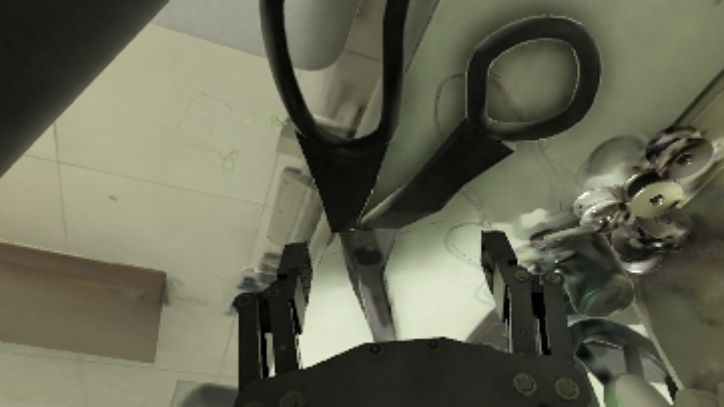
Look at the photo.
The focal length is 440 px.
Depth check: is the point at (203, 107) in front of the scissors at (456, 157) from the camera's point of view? No.
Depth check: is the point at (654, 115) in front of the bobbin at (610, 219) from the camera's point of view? Yes.
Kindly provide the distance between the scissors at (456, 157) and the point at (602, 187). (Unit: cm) 7.0 cm.
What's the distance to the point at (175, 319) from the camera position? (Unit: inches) 67.6 in.
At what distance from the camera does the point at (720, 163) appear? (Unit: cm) 17.2 cm.
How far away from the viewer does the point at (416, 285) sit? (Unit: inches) 9.1 in.
